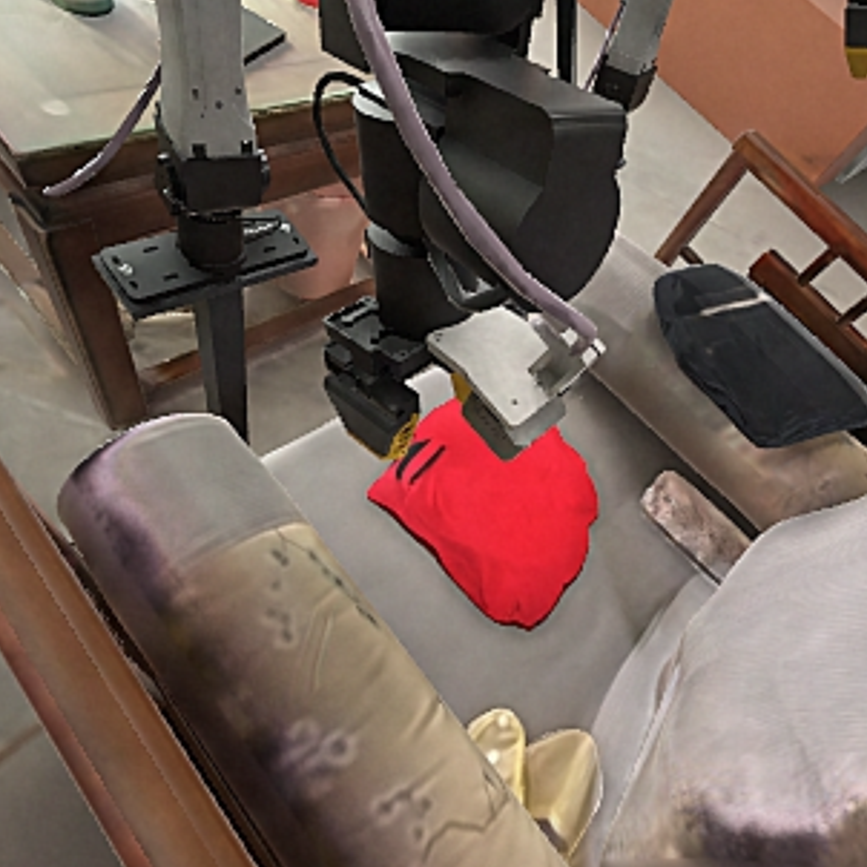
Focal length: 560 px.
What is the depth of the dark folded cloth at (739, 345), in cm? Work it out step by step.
Actual span: about 24.6 cm
Edges: (667, 273), (828, 433)
Span in the image = sqrt((828 - 667)^2 + (433 - 273)^2) = 227 px
Distance = focal length * actual span / span in the image = 560 * 24.6 / 227 = 60.7 cm
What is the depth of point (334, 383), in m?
0.334
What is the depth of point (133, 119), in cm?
45.3
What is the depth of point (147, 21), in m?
0.701
